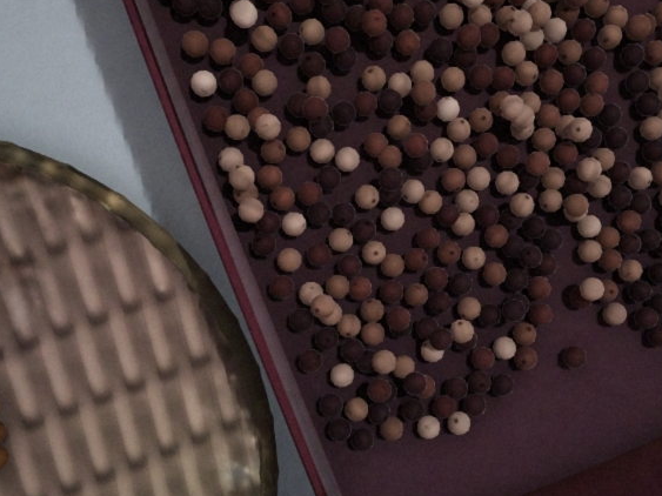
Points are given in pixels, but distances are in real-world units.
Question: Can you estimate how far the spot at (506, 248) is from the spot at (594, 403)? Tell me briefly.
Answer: About 2.6 inches, straight-line.

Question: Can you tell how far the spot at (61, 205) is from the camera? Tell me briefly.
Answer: Roughly 7.8 inches.

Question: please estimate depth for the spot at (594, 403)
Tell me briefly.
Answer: Maybe 8.7 inches.

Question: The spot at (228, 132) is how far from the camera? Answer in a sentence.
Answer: The camera is 8.1 inches from the spot at (228, 132).

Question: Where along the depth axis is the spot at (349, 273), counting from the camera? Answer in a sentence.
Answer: It's roughly 8.2 inches from the lens.

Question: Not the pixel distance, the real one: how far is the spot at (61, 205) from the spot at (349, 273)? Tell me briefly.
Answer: Roughly 3.5 inches in a straight line.

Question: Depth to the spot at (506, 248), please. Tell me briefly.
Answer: 8.3 inches from the camera.

